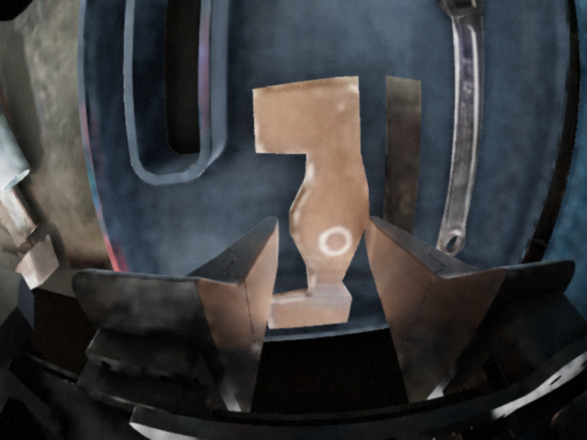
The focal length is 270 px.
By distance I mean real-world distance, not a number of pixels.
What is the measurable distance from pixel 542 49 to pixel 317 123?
15.9 cm

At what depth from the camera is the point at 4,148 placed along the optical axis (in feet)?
0.313

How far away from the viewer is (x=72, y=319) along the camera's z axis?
0.503ft

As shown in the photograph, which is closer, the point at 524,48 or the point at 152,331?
the point at 152,331

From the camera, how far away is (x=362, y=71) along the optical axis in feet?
0.366

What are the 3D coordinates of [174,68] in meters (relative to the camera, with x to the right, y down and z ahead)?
(-0.060, -0.076, 0.112)

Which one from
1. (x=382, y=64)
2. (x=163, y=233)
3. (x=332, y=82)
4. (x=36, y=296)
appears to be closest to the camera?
(x=332, y=82)

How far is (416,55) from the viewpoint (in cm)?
10.8

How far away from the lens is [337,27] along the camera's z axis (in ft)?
0.333

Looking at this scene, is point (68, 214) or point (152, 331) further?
point (68, 214)

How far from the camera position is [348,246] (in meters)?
0.111

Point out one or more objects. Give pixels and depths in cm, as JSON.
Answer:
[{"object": "silver wrench", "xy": [470, 114], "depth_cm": 11.7}, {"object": "flat metal strip", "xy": [396, 204], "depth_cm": 14.0}]

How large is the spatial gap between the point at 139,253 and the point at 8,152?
0.387ft

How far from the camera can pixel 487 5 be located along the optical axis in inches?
3.60

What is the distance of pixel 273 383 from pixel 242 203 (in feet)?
0.341

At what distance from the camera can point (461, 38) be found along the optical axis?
100 millimetres

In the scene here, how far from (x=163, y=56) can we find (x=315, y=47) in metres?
0.069

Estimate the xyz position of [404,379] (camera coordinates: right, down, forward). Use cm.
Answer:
(3.6, 5.1, 7.2)
